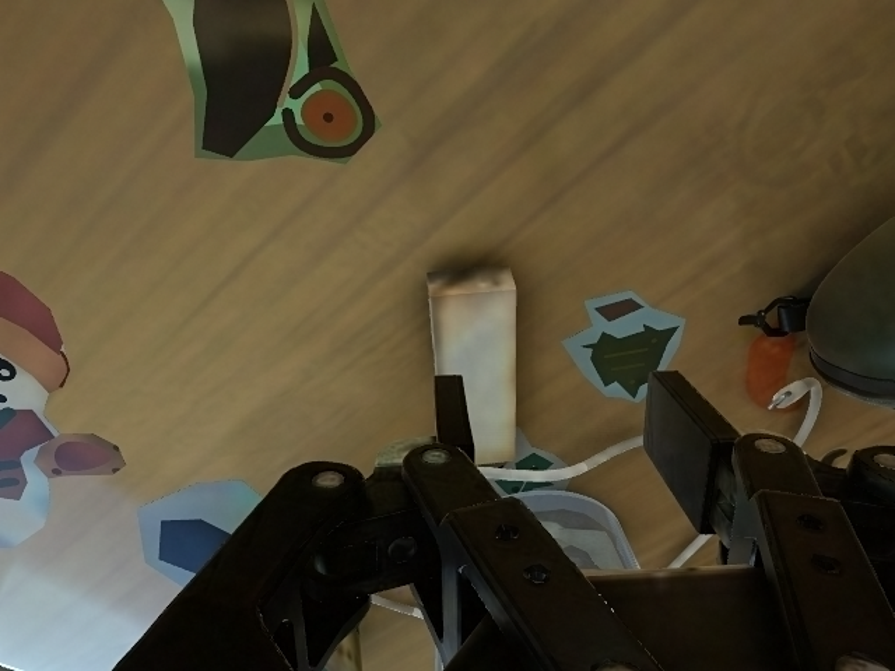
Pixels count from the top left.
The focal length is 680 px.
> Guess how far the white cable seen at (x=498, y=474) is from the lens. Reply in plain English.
Estimated at 22.0 cm.
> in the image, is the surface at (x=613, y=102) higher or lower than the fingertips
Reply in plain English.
The surface at (x=613, y=102) is higher in the image.
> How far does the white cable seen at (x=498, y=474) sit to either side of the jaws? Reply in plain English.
Best guess: 0.8 cm to the left.
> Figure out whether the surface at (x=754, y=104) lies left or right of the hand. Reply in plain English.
Should be right.
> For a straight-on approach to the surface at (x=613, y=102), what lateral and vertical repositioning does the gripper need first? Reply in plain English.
2.1 cm to the right and 7.1 cm up, then it's aligned.
